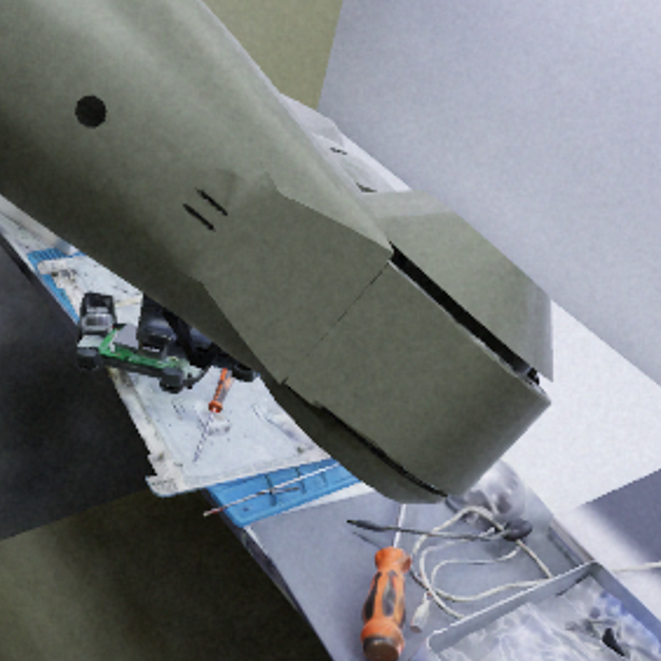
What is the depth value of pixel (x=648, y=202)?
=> It's 1.234m away.
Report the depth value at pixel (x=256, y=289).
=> 0.380m from the camera.
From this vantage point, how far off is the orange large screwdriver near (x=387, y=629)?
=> About 0.834m from the camera.
